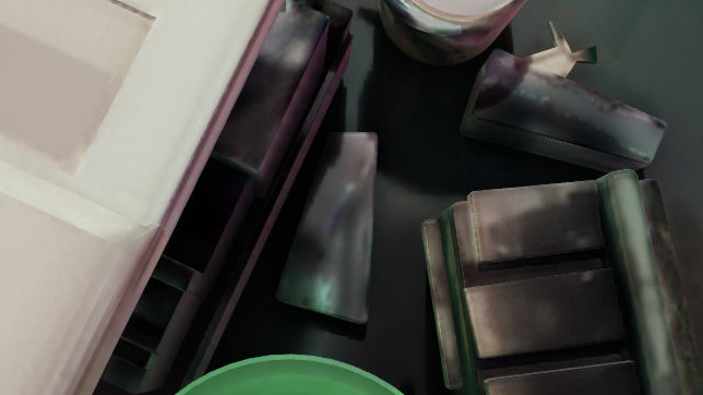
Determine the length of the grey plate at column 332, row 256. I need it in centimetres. I'd put the grey plate at column 332, row 256 at 6.4 centimetres.
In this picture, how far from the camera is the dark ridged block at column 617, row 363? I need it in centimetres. 25.8 centimetres.
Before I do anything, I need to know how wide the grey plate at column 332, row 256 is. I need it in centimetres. Probably around 2.6 centimetres.
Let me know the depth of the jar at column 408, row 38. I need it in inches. Depth: 12.8 inches.
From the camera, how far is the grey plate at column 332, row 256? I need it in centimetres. It's about 32.8 centimetres away.
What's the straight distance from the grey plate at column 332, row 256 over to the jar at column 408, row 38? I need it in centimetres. About 7.9 centimetres, straight-line.
